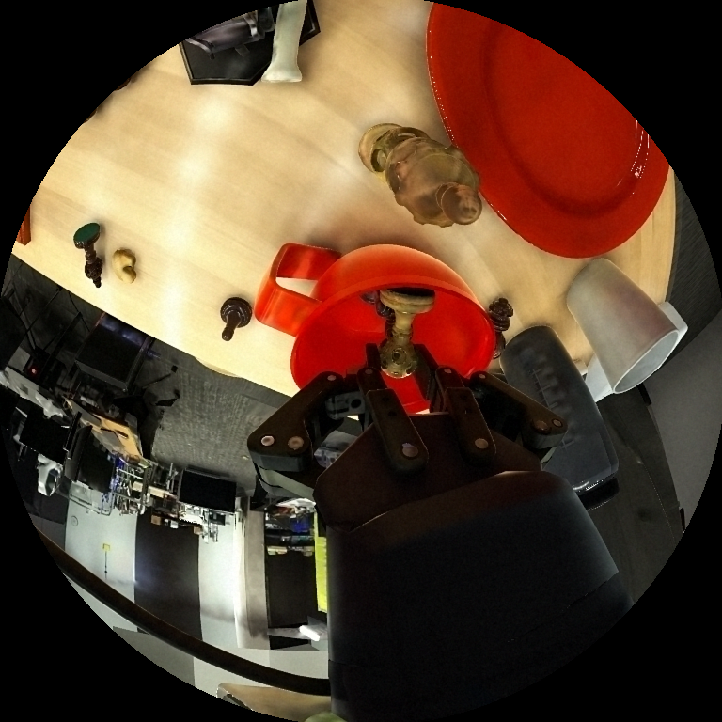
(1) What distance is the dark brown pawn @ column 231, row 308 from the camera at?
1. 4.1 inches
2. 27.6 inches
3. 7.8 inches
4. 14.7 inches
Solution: 3. 7.8 inches
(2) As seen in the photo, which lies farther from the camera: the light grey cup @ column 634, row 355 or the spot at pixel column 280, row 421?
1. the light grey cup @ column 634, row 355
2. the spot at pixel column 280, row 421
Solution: 1. the light grey cup @ column 634, row 355
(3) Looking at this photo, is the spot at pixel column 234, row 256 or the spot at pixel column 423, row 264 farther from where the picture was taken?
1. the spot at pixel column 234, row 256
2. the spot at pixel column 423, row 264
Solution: 1. the spot at pixel column 234, row 256
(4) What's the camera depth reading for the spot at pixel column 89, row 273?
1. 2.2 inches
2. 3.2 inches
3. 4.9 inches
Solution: 3. 4.9 inches
